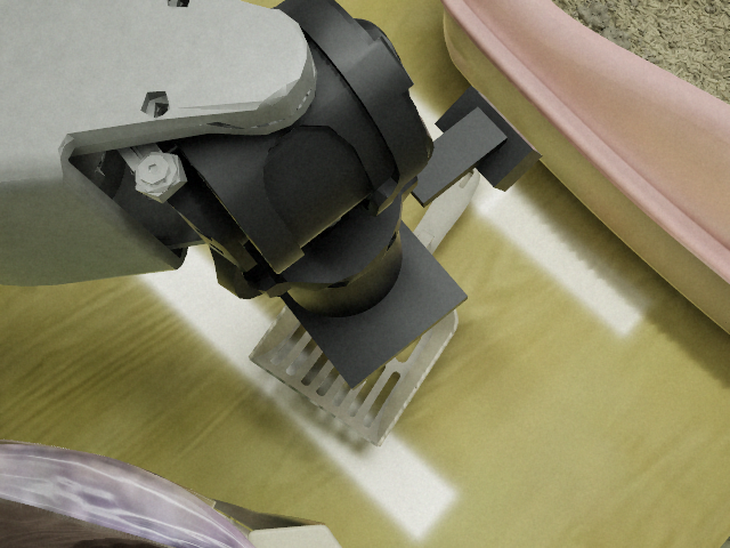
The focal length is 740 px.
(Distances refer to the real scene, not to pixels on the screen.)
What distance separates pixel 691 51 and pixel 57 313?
19.98 inches

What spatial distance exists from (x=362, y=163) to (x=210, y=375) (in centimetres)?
31.4

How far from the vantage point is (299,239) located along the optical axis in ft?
0.701

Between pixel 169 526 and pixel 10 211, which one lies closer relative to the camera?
pixel 169 526

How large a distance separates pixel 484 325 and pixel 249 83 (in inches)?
14.55

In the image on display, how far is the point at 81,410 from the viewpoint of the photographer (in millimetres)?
471

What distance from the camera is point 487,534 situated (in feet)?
1.566

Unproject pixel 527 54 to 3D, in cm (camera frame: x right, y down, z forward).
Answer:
(10.2, -13.7, 46.6)

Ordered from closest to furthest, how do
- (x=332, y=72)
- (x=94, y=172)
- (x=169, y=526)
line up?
(x=169, y=526) < (x=332, y=72) < (x=94, y=172)

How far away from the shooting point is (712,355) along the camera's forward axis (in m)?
0.535

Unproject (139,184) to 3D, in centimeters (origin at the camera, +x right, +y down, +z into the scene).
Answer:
(-5.7, -2.2, 18.7)

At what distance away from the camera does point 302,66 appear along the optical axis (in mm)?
179

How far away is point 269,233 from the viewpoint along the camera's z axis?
0.660 feet

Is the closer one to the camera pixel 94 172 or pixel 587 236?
pixel 94 172

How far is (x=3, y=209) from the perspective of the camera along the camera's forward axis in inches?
7.67

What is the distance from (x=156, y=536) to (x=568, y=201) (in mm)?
456

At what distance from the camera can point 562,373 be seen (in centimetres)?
51.7
